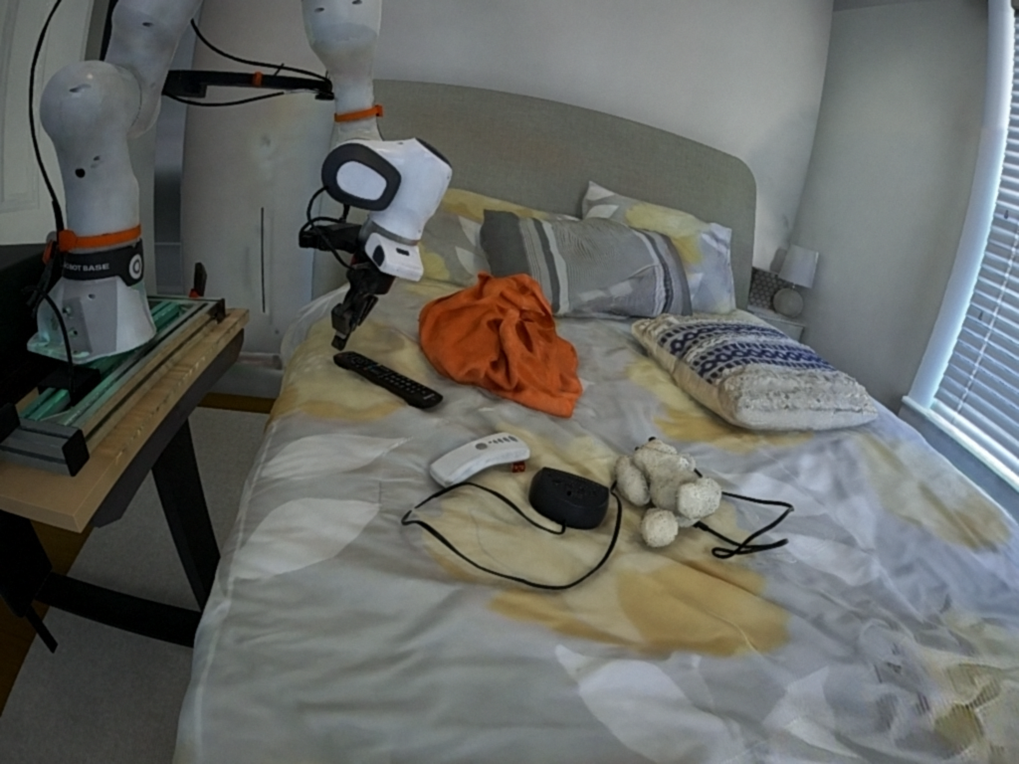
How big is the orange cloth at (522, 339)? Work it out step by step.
True size ≈ 32.4 cm
Edges: (425, 305), (577, 358)
Apparent size = sqrt((577 - 425)^2 + (358 - 305)^2) = 161 px
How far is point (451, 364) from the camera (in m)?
0.800
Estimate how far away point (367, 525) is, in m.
0.492
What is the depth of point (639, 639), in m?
0.420
